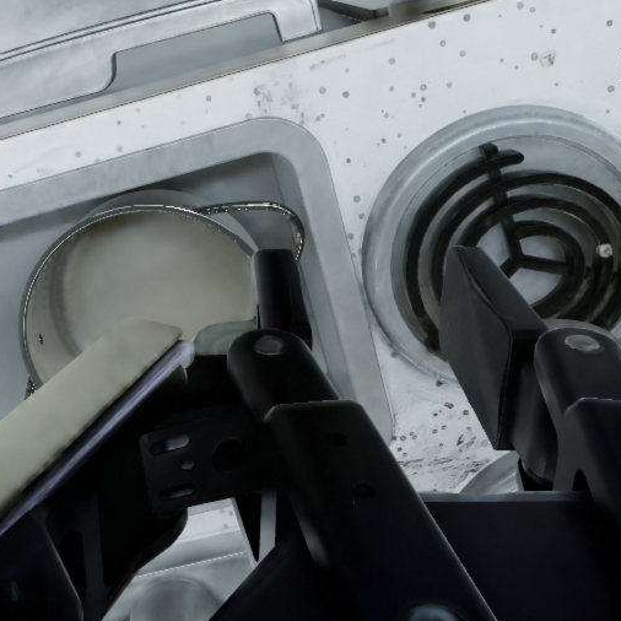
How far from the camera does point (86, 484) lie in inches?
4.00

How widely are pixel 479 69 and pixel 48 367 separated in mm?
252

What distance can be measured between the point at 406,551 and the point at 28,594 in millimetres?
36

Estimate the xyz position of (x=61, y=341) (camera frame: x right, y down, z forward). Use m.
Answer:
(-0.135, 0.017, 0.463)

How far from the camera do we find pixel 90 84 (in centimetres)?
48.8

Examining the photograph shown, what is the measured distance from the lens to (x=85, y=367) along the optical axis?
11.0cm

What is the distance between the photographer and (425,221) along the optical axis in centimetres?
38.4

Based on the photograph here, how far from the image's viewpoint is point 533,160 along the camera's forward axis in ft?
1.28

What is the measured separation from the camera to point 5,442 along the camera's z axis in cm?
9.5

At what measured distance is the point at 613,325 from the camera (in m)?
0.41

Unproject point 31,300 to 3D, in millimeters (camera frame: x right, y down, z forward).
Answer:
(-135, -5, 410)

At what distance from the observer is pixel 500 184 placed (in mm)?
382

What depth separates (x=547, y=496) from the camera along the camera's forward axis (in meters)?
0.11

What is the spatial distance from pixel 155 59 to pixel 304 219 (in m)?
0.30

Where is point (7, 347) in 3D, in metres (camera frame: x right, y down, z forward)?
(-0.170, 0.021, 0.477)
